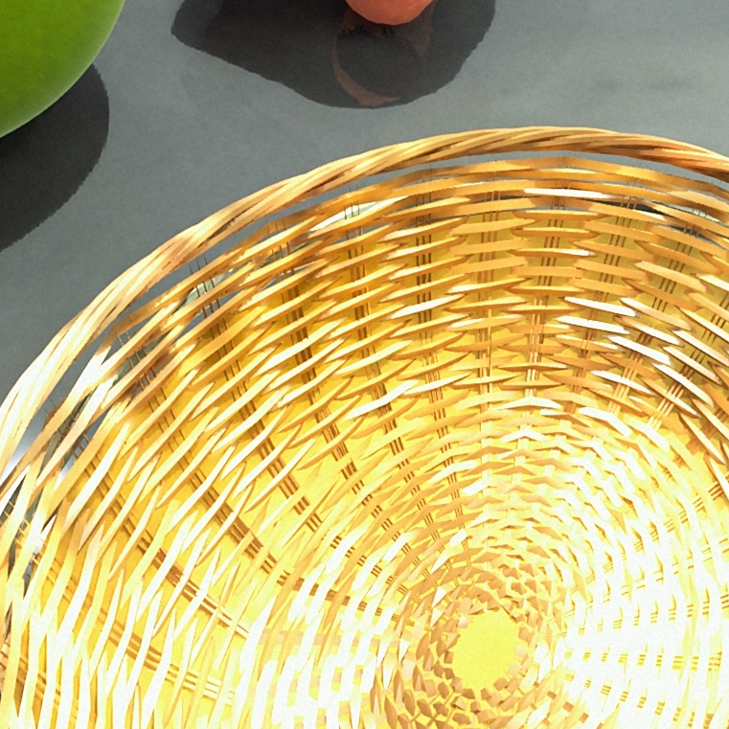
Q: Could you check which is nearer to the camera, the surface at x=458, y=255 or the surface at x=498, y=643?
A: the surface at x=498, y=643
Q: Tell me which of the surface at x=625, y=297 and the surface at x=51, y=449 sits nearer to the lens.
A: the surface at x=51, y=449
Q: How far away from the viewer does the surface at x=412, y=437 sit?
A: approximately 269 millimetres
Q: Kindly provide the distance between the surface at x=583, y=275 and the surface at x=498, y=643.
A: approximately 99 millimetres
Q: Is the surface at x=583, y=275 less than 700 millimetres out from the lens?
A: yep
